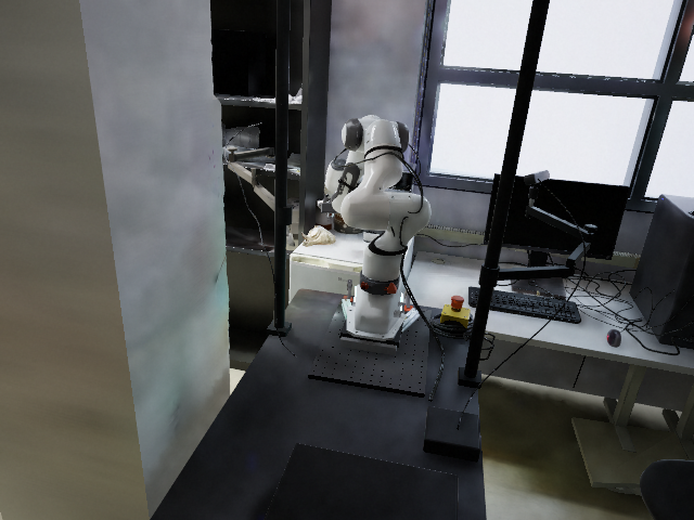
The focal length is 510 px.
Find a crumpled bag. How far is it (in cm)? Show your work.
Location: (318, 232)
Edges: (302, 237), (331, 234)
Apparent size = √((331 − 302)² + (237 − 234)²) = 29 px
Real size ≈ 13.7 cm
Depth = focal length × real size / apparent size = 510 × 13.7 / 29 = 240.9 cm
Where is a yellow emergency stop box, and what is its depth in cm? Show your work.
Location: (461, 316)
Edges: (452, 324), (462, 297)
Apparent size = √((462 − 452)² + (324 − 297)²) = 29 px
Real size ≈ 9.0 cm
Depth = focal length × real size / apparent size = 510 × 9.0 / 29 = 158.3 cm
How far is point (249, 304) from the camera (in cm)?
303.8
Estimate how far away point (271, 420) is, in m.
1.185
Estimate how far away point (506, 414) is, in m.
2.624
